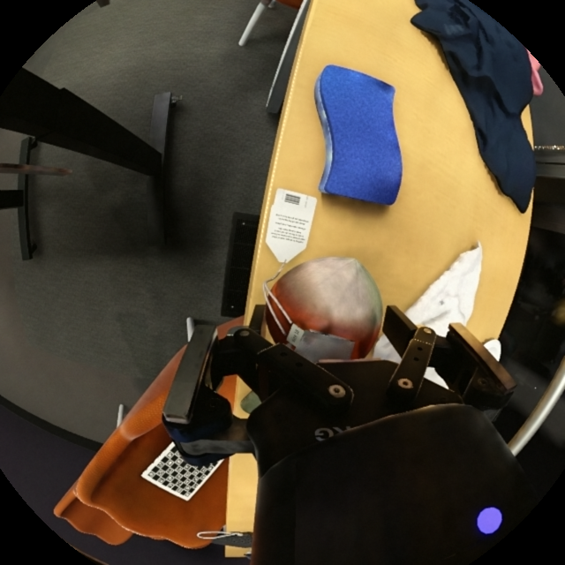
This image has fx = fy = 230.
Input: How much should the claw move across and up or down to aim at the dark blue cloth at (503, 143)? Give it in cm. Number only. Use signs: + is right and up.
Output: 25.4, 19.3
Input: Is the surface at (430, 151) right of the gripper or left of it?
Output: right
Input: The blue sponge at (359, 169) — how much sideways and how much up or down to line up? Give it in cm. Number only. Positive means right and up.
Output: 2.3, 10.4
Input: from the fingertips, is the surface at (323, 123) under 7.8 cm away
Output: no
